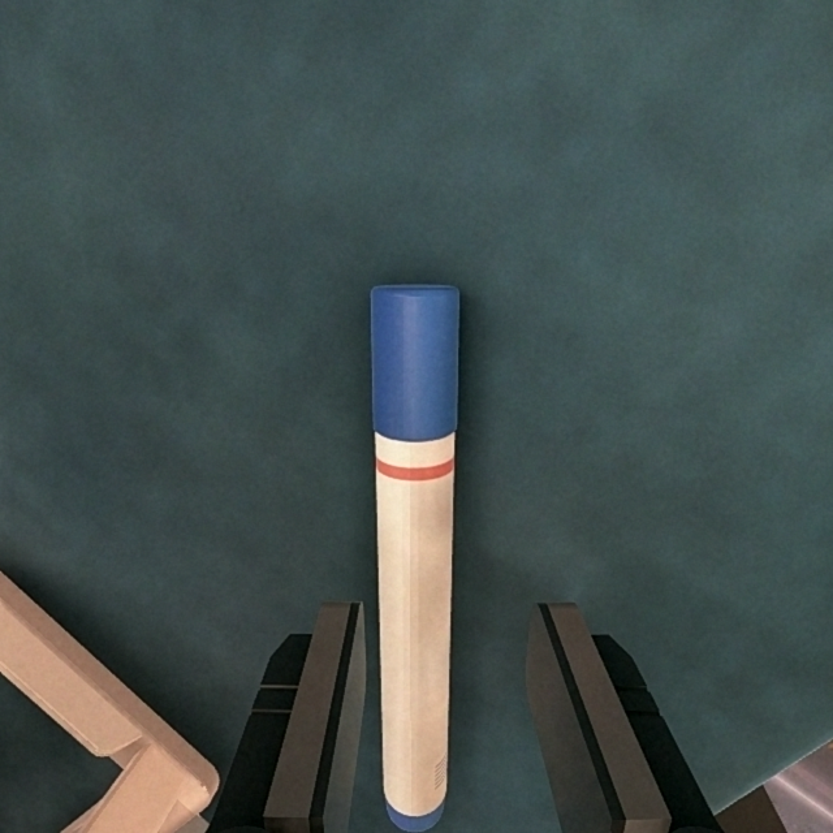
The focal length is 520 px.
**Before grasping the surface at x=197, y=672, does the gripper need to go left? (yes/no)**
Yes

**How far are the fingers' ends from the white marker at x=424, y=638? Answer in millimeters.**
36 millimeters

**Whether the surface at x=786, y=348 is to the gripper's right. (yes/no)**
Yes

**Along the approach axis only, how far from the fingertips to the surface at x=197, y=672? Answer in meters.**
0.055 meters

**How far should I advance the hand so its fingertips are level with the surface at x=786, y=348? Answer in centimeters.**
4.2 centimeters

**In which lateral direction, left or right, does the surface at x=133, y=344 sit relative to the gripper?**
Left

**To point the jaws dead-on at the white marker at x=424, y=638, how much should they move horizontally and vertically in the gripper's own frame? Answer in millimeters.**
4 millimeters to the left and 22 millimeters down

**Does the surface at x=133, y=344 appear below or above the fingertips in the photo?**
Above

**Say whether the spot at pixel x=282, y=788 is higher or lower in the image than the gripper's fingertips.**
Lower

